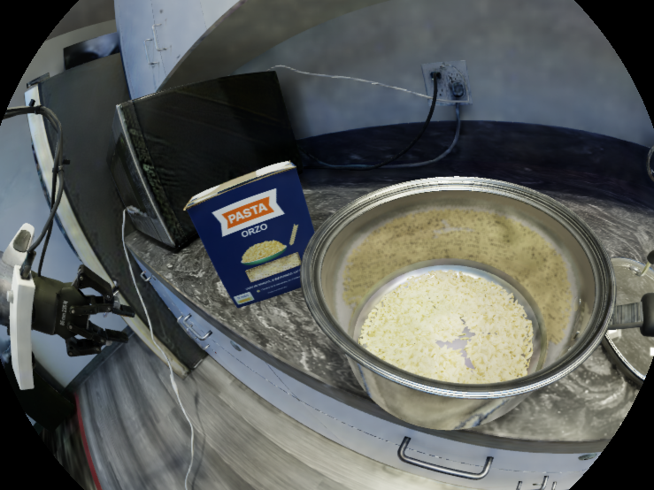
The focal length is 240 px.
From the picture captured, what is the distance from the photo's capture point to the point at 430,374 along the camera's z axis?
5.30 inches

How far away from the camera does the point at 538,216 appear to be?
0.123 metres

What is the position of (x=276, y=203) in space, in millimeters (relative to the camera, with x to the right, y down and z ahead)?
(-46, -37, 212)

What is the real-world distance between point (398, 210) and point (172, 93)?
51.4 cm

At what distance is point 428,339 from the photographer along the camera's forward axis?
0.160 metres

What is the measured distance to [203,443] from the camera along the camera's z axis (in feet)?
2.484

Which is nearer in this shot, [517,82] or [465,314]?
[465,314]

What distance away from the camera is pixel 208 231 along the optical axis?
206mm

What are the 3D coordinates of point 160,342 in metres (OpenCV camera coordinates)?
(-0.890, 0.526, 0.989)

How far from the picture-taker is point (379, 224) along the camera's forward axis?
18.9 centimetres

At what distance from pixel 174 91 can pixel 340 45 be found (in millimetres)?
454

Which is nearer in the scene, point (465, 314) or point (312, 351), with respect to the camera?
point (465, 314)

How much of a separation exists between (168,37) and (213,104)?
1.048 ft

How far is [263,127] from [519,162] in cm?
67.0

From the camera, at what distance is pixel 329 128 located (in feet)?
2.269

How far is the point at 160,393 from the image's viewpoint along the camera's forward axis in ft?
3.352

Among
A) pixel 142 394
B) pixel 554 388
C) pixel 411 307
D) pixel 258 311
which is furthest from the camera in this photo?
pixel 142 394
